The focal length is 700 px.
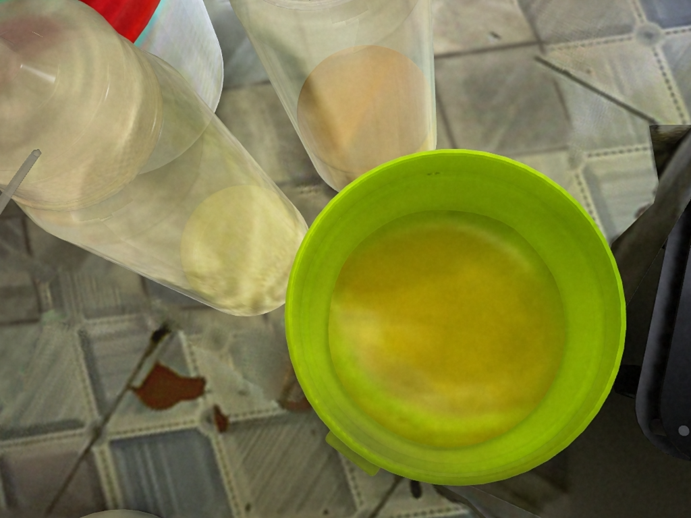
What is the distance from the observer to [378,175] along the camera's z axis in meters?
0.272

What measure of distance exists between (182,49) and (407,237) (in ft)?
0.476

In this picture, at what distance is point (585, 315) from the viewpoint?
283 mm

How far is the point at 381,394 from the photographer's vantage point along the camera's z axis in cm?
30.3

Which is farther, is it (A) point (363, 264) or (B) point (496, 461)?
(A) point (363, 264)

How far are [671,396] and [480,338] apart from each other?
0.637 metres

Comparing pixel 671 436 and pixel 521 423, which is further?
pixel 671 436

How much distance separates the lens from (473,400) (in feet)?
1.012

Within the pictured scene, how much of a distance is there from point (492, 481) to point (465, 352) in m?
0.083

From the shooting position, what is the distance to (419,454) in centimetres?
28.0

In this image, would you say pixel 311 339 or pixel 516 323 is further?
pixel 516 323

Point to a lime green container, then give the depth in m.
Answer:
(459, 277), 0.318 m

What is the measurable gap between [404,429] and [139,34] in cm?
20.0

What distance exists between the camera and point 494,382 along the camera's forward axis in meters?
0.312

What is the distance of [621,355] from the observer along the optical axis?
0.792 feet

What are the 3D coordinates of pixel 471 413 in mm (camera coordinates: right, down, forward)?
(55, 68, 306)

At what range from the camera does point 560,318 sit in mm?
311

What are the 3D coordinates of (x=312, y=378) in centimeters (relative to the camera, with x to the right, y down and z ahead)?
(-1.3, 4.7, 27.5)
